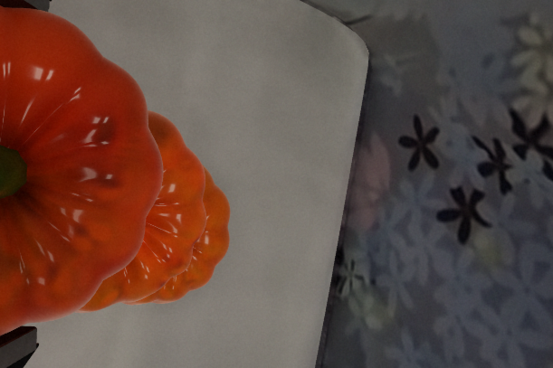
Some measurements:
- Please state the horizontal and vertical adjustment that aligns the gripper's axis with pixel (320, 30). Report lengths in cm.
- right by 10 centimeters; up by 11 centimeters
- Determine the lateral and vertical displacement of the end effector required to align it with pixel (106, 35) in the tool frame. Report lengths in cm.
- left by 3 centimeters; up by 8 centimeters
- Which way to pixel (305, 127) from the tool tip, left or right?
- right
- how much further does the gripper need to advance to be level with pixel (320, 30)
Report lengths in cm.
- 22 centimeters
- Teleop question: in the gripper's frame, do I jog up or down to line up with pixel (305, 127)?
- up
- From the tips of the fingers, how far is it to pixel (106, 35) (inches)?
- 6 inches
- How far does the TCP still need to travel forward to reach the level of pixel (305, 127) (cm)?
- 22 centimeters
